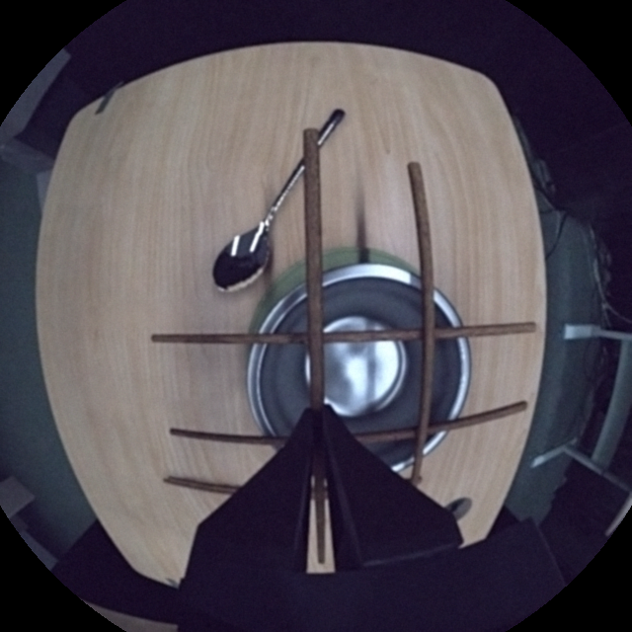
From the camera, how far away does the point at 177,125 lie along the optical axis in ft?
0.57

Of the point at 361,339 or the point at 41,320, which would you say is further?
the point at 41,320

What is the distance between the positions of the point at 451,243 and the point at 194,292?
0.702 feet

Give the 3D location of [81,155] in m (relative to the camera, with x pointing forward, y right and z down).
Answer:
(0.171, -0.290, -0.198)

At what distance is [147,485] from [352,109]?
0.44 meters

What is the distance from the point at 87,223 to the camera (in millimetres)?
178

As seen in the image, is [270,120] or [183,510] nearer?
[270,120]

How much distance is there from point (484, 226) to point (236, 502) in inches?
9.90

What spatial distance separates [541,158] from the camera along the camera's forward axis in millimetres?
788

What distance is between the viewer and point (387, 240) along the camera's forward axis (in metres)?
0.18

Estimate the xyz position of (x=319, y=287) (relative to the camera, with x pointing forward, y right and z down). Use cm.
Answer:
(9.8, 0.1, -1.1)

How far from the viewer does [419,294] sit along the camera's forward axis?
137 mm

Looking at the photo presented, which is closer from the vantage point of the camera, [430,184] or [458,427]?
[458,427]

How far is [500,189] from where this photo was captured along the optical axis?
182 millimetres

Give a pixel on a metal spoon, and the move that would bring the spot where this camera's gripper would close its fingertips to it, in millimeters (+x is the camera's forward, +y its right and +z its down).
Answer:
[230,270], offset (68, -63, -78)

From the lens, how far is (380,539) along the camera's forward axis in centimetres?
2.9

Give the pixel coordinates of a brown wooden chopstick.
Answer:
(163, 338)

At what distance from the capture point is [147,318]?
18.5 centimetres

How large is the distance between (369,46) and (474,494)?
0.53 meters
